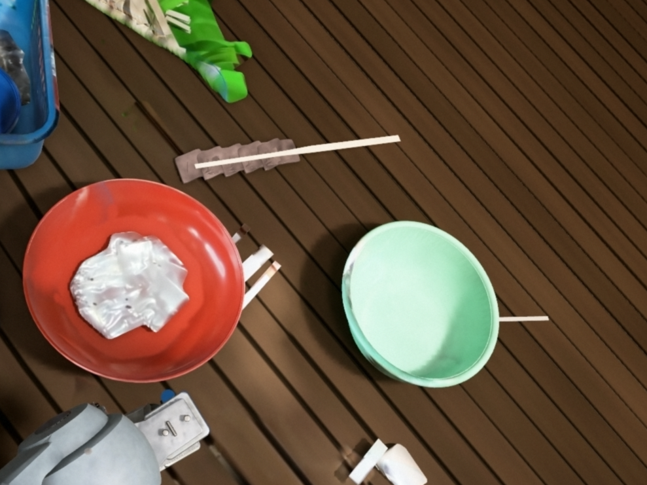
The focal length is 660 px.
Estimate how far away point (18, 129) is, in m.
1.010
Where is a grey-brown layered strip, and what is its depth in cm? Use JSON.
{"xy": [270, 156], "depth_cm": 113.9}
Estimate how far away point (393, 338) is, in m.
1.084
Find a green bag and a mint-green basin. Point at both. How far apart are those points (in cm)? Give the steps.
Green bag: pixel (213, 65), depth ≈ 116.2 cm
Mint-green basin: pixel (409, 282), depth ≈ 113.8 cm
Difference in the image plane ≈ 50.9 cm
Depth difference = 116.2 - 113.8 = 2.4 cm
Total distance = √(difference in the image plane² + depth difference²) = √(50.9² + 2.4²) = 51.0 cm
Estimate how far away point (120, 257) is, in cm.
95.3
